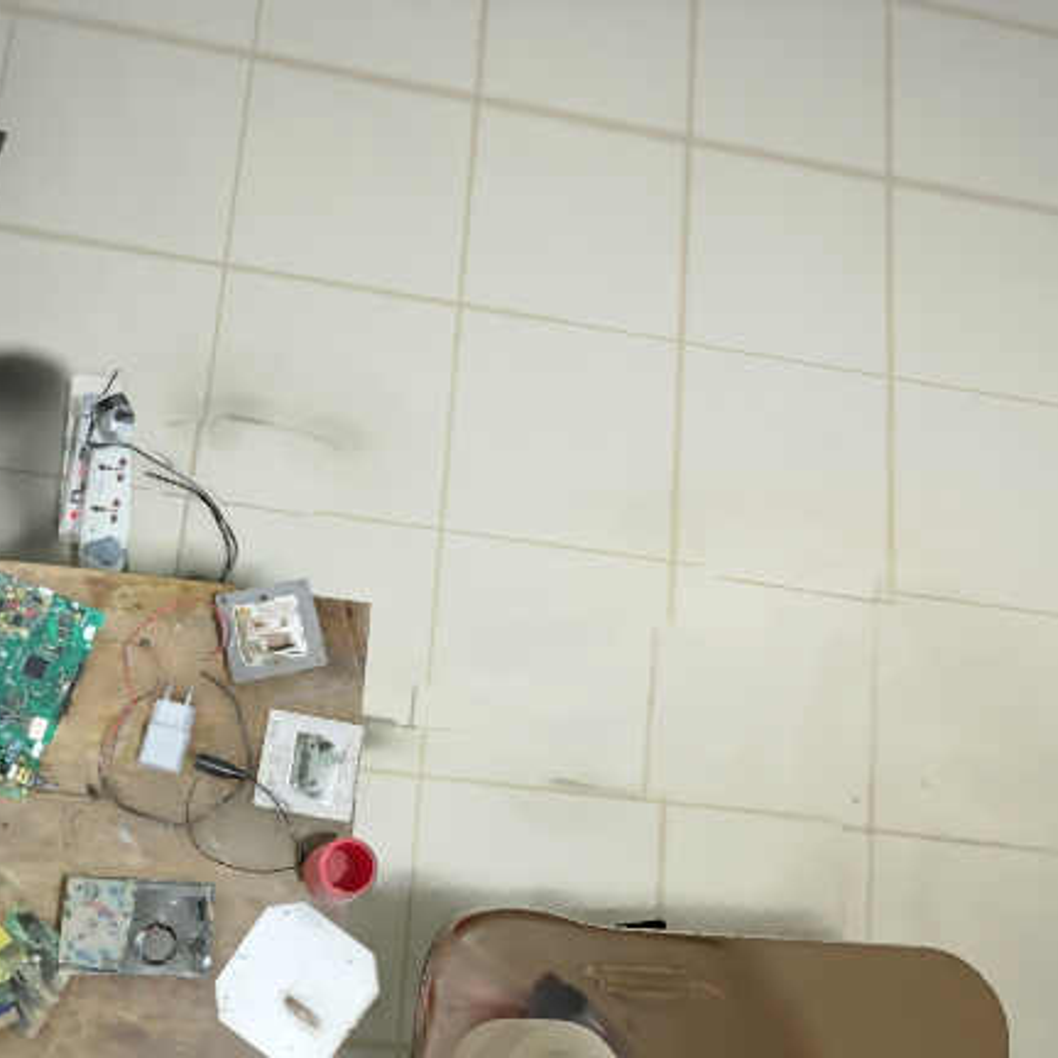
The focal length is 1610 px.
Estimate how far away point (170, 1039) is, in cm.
139.8
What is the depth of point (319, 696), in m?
1.51
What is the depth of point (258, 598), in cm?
150.0
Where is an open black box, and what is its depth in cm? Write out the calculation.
Location: (167, 931)
Edge pixels: (61, 924), (212, 930)
Size in pixels = sqrt((212 - 61)^2 + (930 - 924)^2) = 151 px
True size: about 13.1 cm
Distance = focal length * true size / size in pixels = 1610 * 13.1 / 151 = 139.7 cm
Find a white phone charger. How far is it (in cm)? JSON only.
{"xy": [167, 723], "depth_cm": 145.4}
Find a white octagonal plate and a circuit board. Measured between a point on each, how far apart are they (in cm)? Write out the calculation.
White octagonal plate: pixel (280, 993), depth: about 142.9 cm
Circuit board: pixel (25, 946), depth: about 138.6 cm
Difference in the image plane: about 22.0 cm
Depth difference = 142.9 - 138.6 = 4.3 cm
Straight-line distance = sqrt(difference in the image plane^2 + depth difference^2) = sqrt(22.0^2 + 4.3^2) = 22.4 cm
